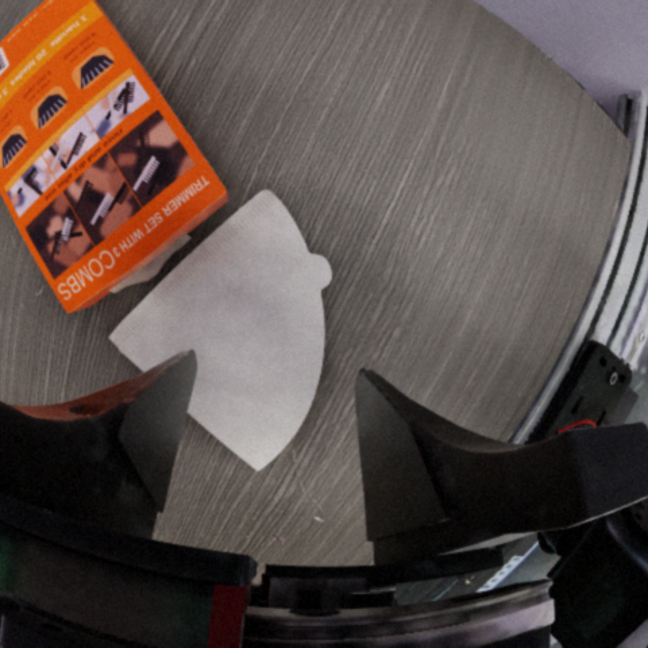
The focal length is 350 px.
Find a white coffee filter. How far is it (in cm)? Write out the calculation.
Position in the image: (278, 316)
Opposite edges: (183, 259), (315, 391)
Size in pixels = √((315 - 183)² + (391 - 259)²) = 187 px
True size ≈ 9.7 cm
Depth = focal length × true size / size in pixels = 350 × 9.7 / 187 = 18.2 cm
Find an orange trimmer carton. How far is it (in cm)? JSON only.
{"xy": [56, 85], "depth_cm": 12.7}
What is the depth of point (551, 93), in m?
0.141
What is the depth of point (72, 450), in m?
0.059
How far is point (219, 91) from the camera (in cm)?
15.2
